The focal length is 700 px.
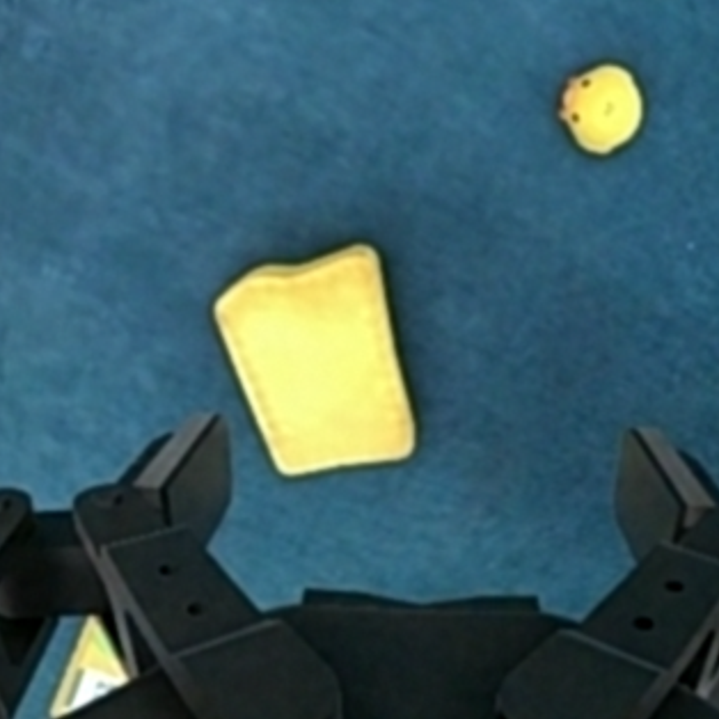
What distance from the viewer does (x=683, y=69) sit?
267 mm

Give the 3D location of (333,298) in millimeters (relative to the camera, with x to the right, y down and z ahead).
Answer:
(-11, -26, 299)

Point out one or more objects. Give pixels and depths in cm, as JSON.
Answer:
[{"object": "yellow sponge", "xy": [301, 374], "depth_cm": 31.5}, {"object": "small round yellow toy", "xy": [598, 115], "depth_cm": 25.4}]

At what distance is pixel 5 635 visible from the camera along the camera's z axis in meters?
0.100

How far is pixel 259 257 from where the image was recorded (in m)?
0.322

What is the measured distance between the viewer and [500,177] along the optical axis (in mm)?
296

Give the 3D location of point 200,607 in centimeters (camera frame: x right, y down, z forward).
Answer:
(-1.9, 2.9, 7.6)

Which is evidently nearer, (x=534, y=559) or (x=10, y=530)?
(x=10, y=530)

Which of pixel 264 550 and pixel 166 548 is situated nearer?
pixel 166 548

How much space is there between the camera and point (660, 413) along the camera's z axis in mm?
333

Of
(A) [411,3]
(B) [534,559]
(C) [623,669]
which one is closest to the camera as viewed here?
(C) [623,669]

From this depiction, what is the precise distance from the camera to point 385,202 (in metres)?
0.306

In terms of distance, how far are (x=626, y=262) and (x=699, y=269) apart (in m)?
0.038

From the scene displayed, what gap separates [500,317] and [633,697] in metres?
0.273

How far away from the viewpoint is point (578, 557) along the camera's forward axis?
37.3 cm

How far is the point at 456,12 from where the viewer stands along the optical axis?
270mm

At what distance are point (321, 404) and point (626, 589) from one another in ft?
0.813

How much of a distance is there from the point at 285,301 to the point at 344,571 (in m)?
0.174
